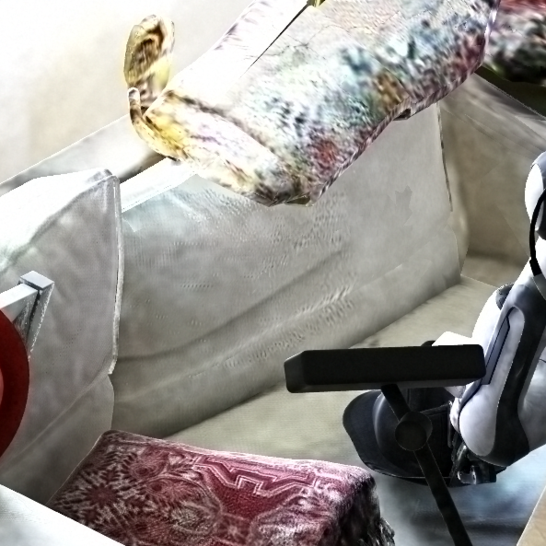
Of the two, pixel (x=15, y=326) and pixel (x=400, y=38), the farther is pixel (x=400, y=38).
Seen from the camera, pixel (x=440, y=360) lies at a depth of 2.92 m.
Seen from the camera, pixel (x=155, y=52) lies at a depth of 4.60 m.
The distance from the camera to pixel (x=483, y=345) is 4.05 m.
